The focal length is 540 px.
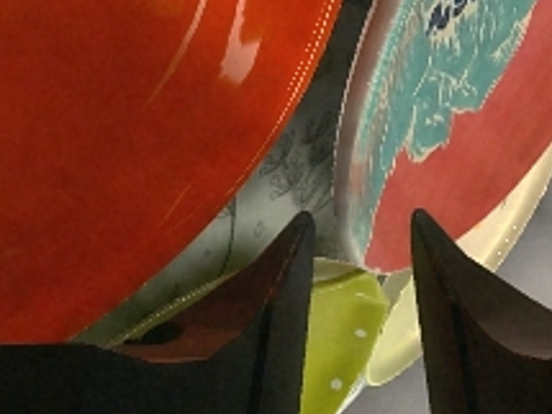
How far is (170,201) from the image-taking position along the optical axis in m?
0.119

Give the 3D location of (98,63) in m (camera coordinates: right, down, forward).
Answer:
(-0.029, -0.026, 0.098)

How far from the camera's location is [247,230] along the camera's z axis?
175 mm

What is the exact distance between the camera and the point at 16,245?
0.109 metres

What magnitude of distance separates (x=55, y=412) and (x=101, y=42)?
73 mm

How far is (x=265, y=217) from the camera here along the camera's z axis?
0.177 metres

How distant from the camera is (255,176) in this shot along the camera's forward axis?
0.159 metres

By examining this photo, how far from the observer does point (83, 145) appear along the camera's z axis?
0.107 m

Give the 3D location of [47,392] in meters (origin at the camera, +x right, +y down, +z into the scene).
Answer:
(-0.014, 0.011, 0.038)

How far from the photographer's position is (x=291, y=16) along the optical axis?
0.106 m

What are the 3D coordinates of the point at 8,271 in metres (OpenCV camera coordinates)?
(-0.047, 0.011, 0.110)

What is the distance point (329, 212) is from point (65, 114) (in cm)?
12.1

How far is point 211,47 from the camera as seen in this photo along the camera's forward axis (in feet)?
0.355

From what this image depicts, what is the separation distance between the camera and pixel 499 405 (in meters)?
0.065
